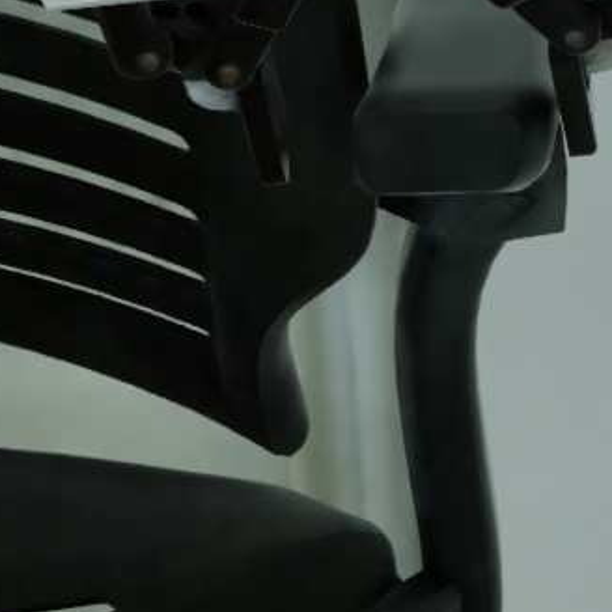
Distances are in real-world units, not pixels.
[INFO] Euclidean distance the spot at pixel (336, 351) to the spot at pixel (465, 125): 2 ft.
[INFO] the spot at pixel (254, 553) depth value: 4 ft.
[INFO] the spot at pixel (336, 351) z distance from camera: 5 ft.
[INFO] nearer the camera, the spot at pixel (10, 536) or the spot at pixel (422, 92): The spot at pixel (422, 92).
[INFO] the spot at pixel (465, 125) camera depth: 3 ft.
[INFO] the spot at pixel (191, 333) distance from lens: 4 ft.
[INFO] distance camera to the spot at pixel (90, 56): 4 ft.
